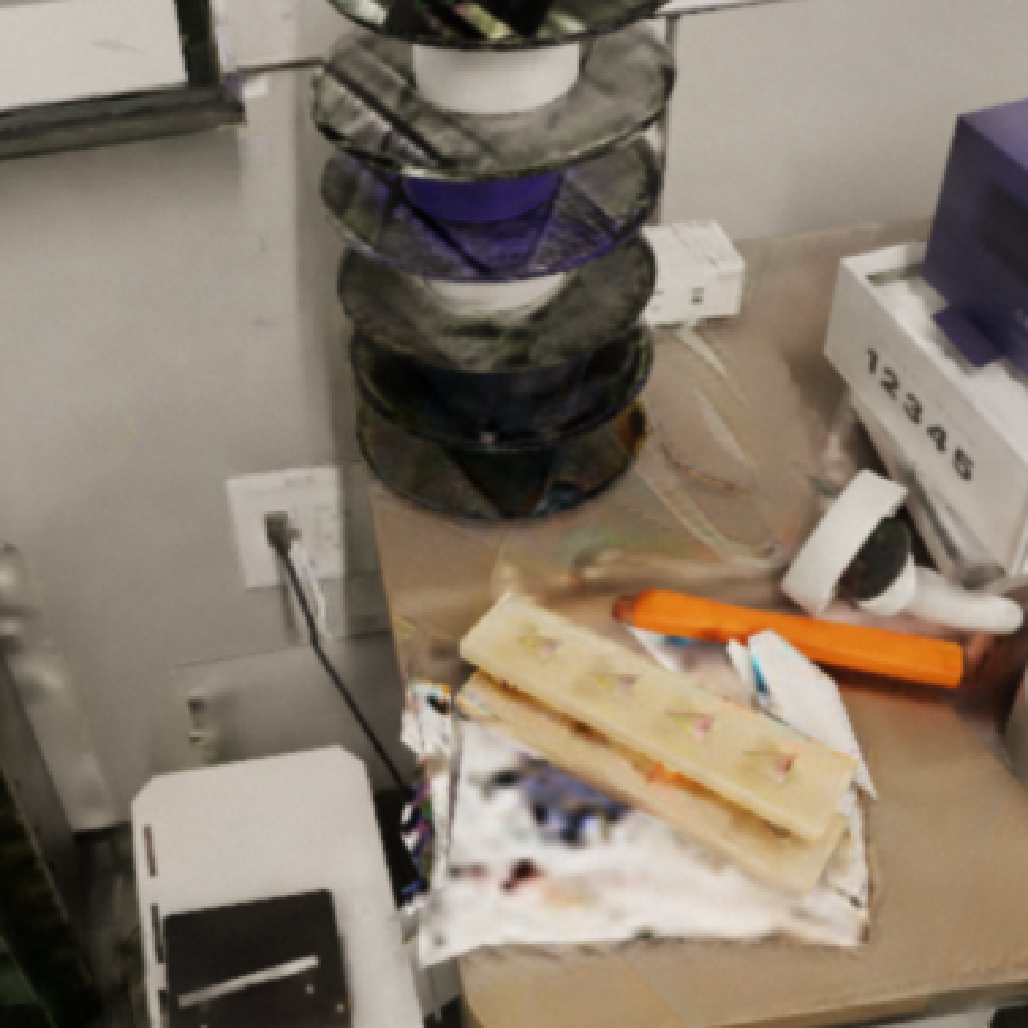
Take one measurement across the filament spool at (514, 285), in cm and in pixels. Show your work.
True size ≈ 19.9 cm
Edge pixels: (348, 319), (655, 257)
Apparent size = √((655 - 348)² + (319 - 257)²) = 313 px
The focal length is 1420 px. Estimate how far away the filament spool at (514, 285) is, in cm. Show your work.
Distance from the camera = focal length · true size / apparent size = 1420 · 19.9 / 313 = 90.3 cm
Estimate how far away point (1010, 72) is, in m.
1.074
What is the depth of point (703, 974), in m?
0.708
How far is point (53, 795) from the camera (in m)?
1.544
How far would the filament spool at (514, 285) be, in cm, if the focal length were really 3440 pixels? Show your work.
Distance from the camera = focal length · true size / apparent size = 3440 · 19.9 / 313 = 218.7 cm
